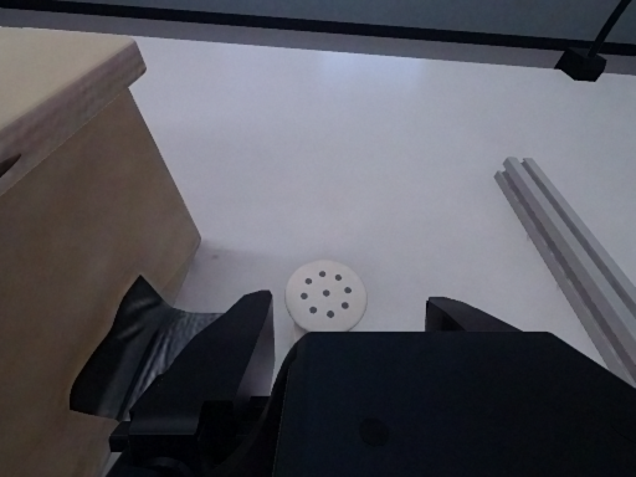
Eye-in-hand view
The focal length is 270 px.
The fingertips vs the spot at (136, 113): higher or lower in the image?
lower
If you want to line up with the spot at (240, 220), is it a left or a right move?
left
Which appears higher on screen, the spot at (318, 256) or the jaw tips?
the spot at (318, 256)
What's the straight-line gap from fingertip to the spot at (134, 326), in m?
approximately 0.088 meters
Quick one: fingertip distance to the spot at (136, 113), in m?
approximately 0.113 meters
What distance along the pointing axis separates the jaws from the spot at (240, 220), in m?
approximately 0.092 meters
